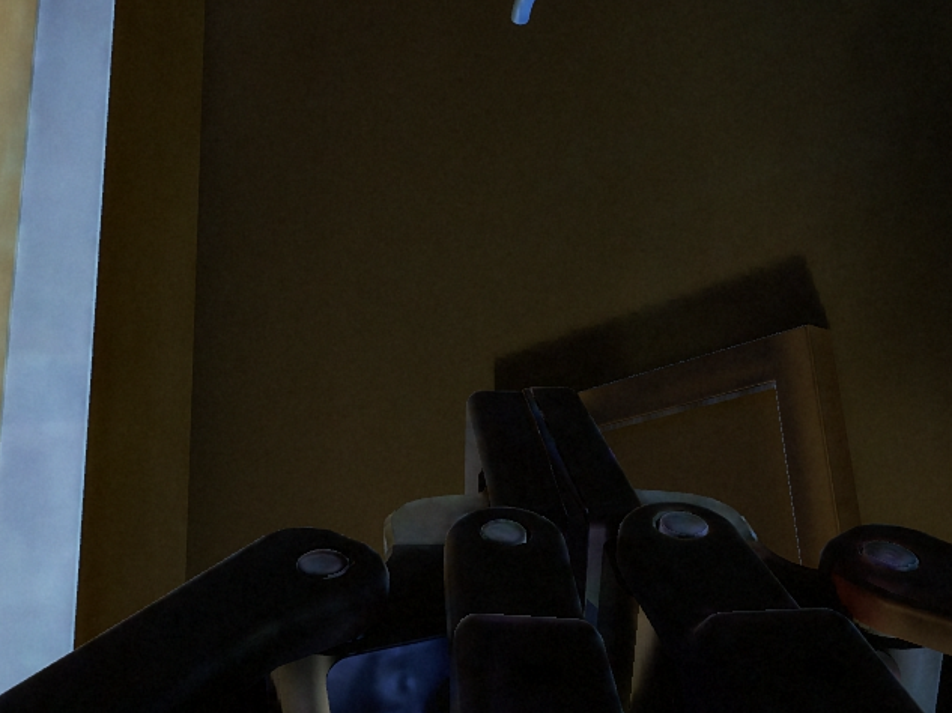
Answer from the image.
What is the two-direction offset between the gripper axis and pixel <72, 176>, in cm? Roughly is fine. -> left: 13 cm and down: 4 cm
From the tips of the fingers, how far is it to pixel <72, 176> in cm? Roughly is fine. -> 39 cm
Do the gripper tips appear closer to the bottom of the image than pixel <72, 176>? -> yes
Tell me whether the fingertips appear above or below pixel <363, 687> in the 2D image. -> above
